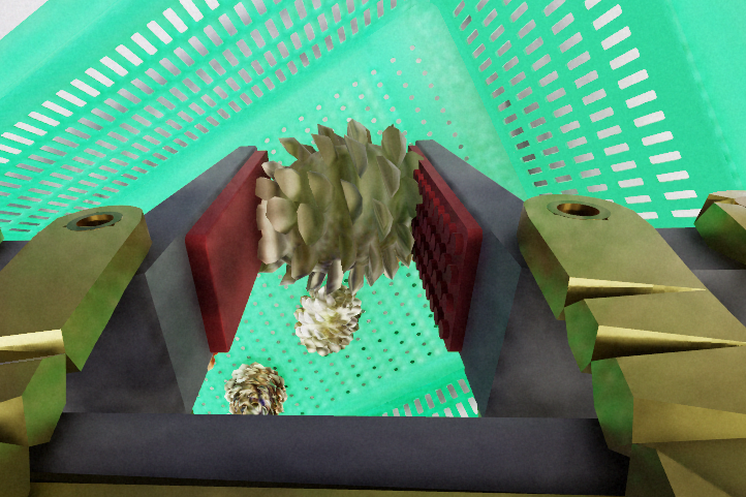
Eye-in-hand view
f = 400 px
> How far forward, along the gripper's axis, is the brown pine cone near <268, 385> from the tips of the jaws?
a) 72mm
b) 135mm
a
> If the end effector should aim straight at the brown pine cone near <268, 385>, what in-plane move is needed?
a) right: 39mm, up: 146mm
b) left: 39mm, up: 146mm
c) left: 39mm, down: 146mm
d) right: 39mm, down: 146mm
c
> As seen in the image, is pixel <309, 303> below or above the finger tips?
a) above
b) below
b
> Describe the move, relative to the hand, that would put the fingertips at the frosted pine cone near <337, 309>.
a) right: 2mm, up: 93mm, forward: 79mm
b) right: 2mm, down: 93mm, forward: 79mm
b
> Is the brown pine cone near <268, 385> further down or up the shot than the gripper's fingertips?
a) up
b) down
b
